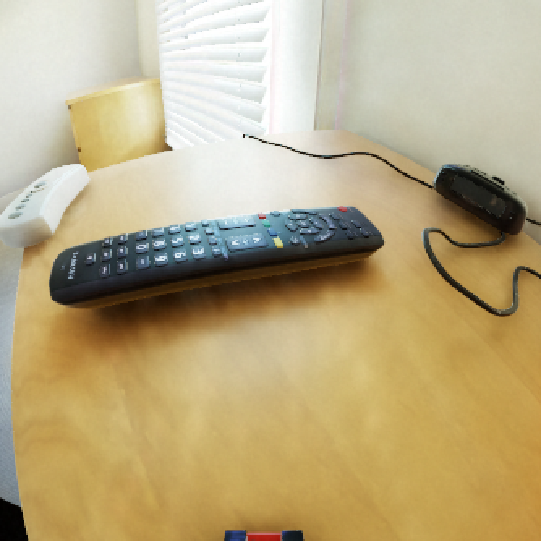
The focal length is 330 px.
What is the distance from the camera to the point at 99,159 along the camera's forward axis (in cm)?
139.3

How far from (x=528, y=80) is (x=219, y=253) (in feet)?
1.271

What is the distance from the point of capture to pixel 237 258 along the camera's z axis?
0.181 m

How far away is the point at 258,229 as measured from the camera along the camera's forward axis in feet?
0.665

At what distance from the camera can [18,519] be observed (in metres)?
0.329

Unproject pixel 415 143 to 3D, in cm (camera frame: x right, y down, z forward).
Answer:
(21.2, -19.4, 43.1)

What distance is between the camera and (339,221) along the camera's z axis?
21.9 cm

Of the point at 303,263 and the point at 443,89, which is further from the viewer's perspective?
the point at 443,89

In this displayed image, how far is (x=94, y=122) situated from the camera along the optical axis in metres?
1.281

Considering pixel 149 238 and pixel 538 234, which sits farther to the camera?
pixel 538 234

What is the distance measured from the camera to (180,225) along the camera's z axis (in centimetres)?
20.2

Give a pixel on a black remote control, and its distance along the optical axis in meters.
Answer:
(247, 240), 0.191 meters

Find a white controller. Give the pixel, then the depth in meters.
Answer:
(60, 188), 0.267 meters

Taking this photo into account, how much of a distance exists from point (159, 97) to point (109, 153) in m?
0.358

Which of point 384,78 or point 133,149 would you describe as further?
point 133,149

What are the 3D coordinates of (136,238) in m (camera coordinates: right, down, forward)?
(-0.080, -0.021, 0.187)

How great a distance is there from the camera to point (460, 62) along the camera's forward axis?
0.314 m

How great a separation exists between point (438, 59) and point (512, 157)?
0.164 meters

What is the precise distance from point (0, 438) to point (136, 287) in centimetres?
113.4

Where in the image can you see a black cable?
(455, 284)
